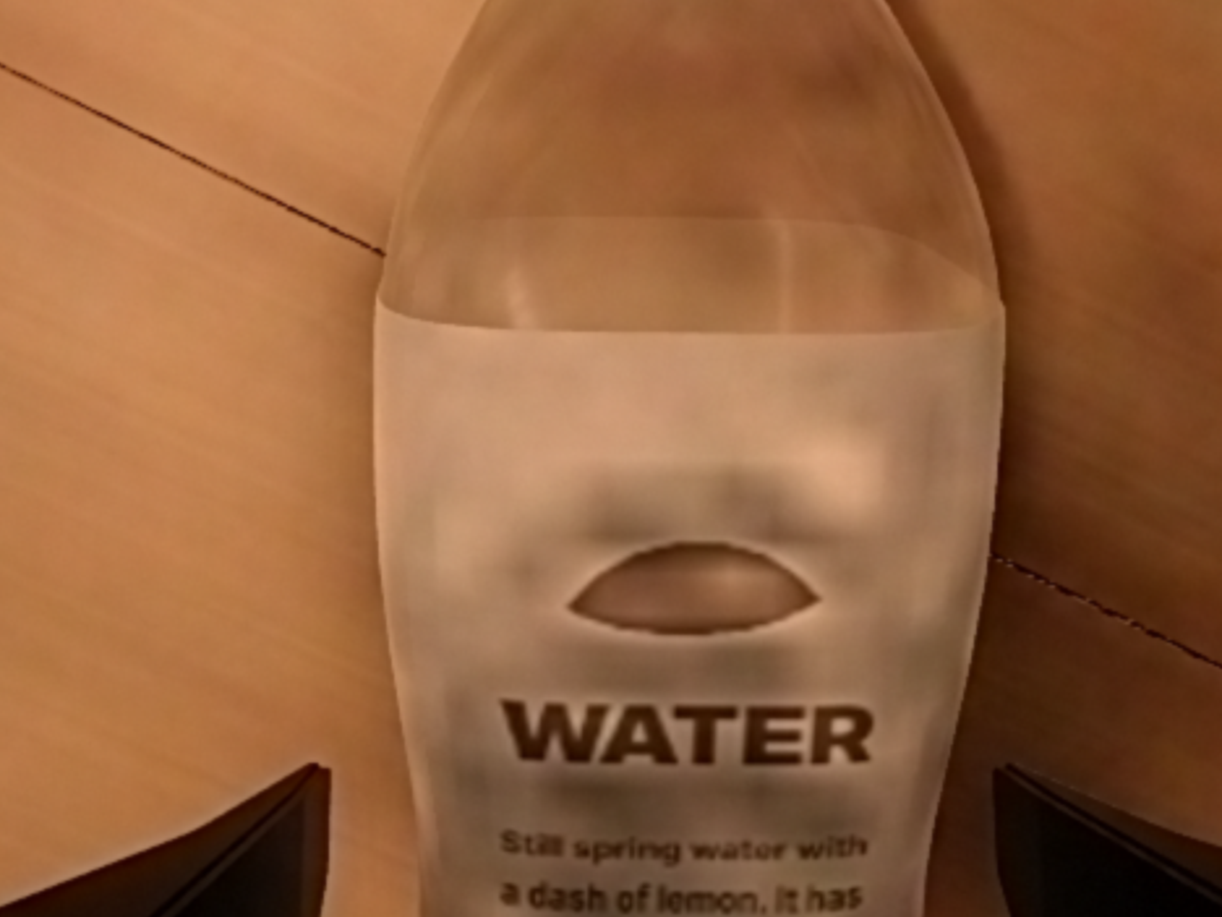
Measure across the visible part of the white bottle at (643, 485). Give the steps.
True size ≈ 5.3 cm
Edges: (376, 485), (994, 485)
Apparent size = 994 - 376 = 618 px
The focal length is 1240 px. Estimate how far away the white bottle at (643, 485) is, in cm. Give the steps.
Distance from the camera = focal length · true size / apparent size = 1240 · 5.3 / 618 = 10.6 cm
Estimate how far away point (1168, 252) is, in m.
0.15
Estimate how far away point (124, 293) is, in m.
0.16
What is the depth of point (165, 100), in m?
0.15
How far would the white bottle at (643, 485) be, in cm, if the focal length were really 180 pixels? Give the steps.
Distance from the camera = focal length · true size / apparent size = 180 · 5.3 / 618 = 1.5 cm
